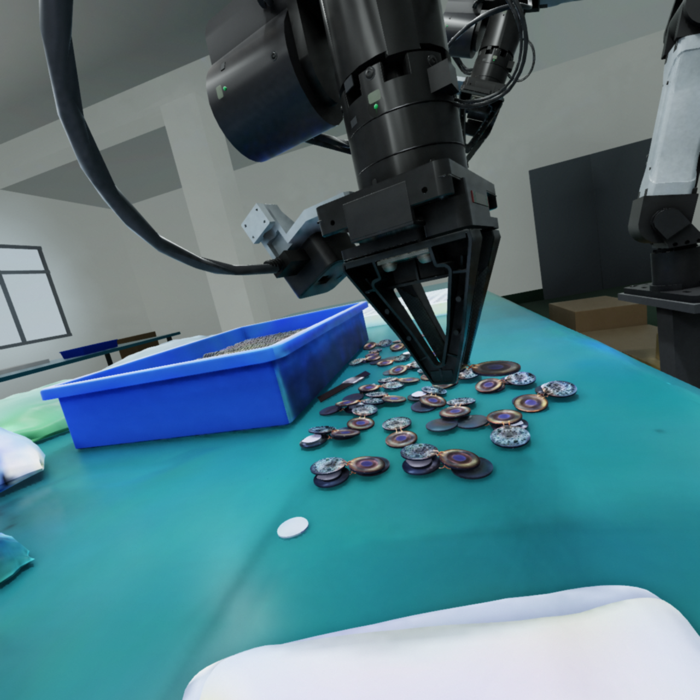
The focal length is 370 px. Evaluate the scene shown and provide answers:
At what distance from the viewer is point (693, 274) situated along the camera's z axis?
1.759ft

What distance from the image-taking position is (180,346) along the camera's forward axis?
0.638 meters

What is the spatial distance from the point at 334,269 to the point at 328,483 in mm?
138

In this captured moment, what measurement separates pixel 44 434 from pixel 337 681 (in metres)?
0.594

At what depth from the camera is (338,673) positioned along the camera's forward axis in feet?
0.368

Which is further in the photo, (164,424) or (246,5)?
(164,424)

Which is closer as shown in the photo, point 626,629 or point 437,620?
point 626,629

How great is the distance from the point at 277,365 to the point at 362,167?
0.221m

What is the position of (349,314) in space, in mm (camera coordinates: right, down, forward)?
(0, -58, 607)

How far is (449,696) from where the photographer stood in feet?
0.323

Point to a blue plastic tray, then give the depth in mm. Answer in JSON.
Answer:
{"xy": [139, 390], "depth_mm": 398}

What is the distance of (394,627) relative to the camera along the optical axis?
129 millimetres

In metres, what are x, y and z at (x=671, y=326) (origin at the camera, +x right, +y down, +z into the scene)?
(0.499, -0.036, 0.568)

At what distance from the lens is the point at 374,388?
1.355ft

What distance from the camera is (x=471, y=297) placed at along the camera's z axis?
178 mm

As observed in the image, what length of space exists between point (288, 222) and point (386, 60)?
9.9cm

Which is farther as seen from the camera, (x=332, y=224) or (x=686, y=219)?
(x=686, y=219)

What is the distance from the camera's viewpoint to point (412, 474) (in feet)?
0.749
